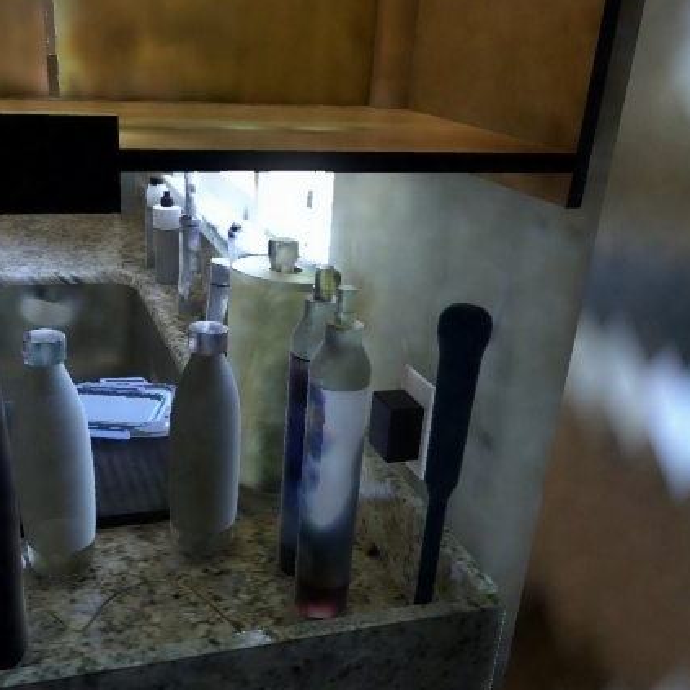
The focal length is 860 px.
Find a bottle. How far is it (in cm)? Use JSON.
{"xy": [194, 527], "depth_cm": 101.0}
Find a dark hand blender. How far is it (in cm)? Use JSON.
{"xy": [454, 398], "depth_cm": 76.0}
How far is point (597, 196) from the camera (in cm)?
63.7
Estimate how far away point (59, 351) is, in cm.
88.7
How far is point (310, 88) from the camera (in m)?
0.858
